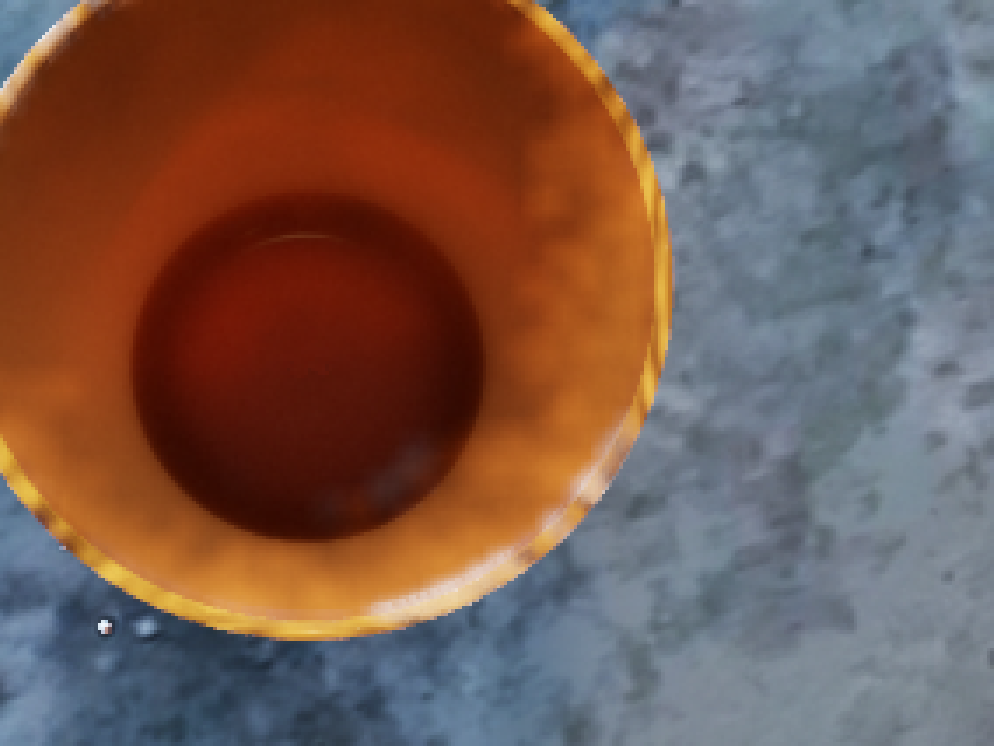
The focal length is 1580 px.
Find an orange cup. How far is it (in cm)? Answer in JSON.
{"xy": [281, 401], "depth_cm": 24.5}
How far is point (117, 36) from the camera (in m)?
0.177
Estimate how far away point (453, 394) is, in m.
0.245
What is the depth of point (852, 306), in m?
0.253
